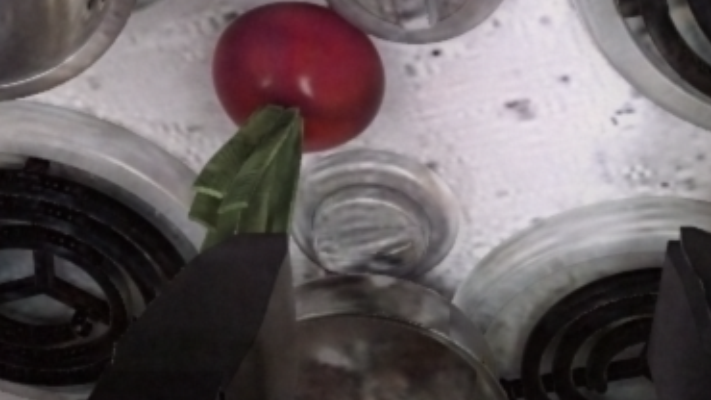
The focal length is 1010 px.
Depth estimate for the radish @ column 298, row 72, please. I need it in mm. Around 267mm.
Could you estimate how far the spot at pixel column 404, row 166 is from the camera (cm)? 30.3cm from the camera.
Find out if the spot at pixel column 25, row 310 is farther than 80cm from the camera No.
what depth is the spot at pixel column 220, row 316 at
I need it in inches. 5.0in.
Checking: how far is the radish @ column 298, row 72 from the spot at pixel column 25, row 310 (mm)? Looks like 155mm.
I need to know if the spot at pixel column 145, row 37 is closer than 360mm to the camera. Yes.
